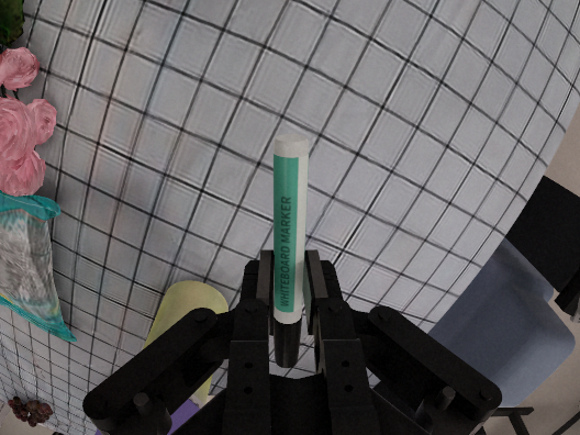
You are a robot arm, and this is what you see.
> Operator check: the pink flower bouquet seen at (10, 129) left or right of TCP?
left
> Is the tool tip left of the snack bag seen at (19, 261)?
No
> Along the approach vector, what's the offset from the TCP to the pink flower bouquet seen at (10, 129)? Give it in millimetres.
79
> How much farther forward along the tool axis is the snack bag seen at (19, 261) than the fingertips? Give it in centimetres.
11.6
